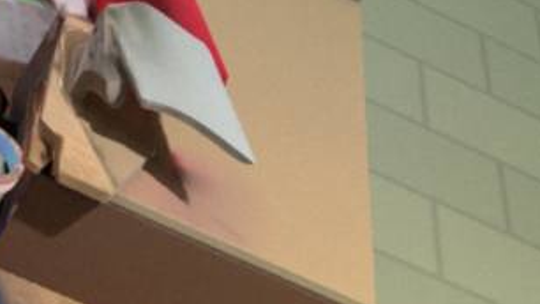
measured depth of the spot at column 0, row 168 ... 2.0 m
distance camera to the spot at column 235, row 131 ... 2.0 m
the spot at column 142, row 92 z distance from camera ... 2.0 m
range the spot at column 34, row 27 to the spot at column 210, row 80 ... 0.5 m
